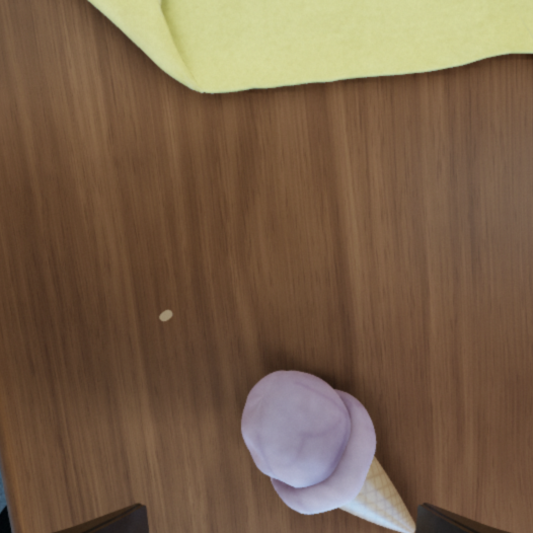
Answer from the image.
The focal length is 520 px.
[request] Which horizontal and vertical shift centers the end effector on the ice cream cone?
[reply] right: 12 mm, then up: 8 mm
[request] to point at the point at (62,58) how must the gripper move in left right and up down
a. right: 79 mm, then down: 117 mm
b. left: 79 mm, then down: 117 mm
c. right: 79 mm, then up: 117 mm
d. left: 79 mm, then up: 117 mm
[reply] d.
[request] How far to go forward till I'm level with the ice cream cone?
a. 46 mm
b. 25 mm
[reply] b.
